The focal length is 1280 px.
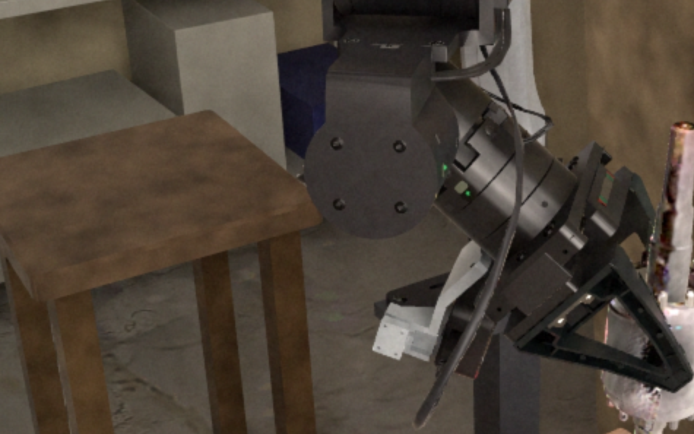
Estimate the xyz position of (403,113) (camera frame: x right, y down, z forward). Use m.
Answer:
(0.023, -0.042, 0.511)

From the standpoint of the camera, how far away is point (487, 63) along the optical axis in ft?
1.835

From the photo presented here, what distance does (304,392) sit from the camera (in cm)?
146.1

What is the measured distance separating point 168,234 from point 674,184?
30.85 inches

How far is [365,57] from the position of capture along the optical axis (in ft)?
1.749

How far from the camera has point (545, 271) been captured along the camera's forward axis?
22.51 inches

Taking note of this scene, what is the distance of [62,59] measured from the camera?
7.875 ft

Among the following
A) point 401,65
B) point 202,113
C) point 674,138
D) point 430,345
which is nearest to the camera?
point 401,65

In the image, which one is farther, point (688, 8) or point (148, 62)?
point (148, 62)

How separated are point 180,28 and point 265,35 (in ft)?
0.494

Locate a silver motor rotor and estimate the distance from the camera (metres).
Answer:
(664, 262), 0.597 metres

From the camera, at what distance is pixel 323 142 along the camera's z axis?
524 millimetres

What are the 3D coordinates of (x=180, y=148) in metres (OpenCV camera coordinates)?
(-0.192, -0.080, 1.488)

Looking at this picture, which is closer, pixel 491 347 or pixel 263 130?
pixel 491 347

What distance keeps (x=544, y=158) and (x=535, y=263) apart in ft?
0.187

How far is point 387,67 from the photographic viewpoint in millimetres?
517

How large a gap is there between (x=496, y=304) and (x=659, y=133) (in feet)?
2.303

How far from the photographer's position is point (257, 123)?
7.334 feet
